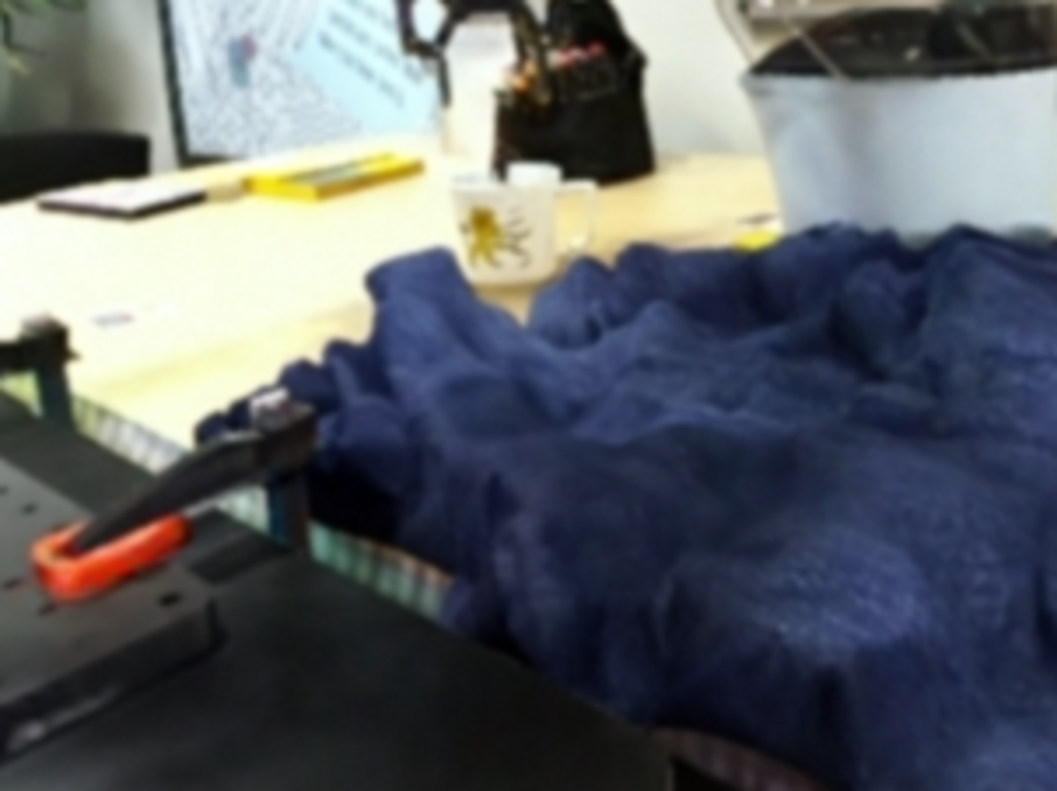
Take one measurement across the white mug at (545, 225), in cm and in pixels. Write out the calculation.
Actual span ≈ 11.5 cm
Edges: (455, 225), (597, 225)
Span in the image = 597 - 455 = 142 px
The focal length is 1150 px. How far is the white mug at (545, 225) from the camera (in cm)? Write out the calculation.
Depth = focal length * actual span / span in the image = 1150 * 11.5 / 142 = 93.1 cm
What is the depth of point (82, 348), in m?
0.87
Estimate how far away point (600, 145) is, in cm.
132.1
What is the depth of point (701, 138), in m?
1.57
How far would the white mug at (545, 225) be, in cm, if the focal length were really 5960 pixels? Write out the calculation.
Depth = focal length * actual span / span in the image = 5960 * 11.5 / 142 = 482.7 cm
